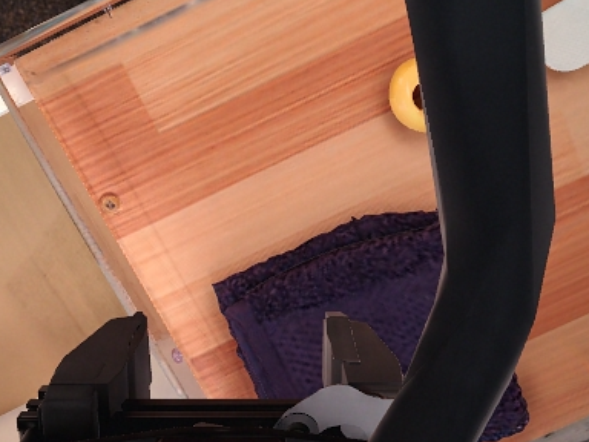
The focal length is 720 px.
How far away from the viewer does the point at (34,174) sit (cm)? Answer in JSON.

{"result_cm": 37.6}

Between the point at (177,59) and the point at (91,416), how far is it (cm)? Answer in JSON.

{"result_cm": 14.7}

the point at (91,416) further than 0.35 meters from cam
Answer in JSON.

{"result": false}

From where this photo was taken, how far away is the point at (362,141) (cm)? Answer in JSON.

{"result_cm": 28.2}

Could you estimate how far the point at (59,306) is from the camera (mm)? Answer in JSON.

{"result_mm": 398}

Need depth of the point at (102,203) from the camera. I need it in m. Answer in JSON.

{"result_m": 0.279}

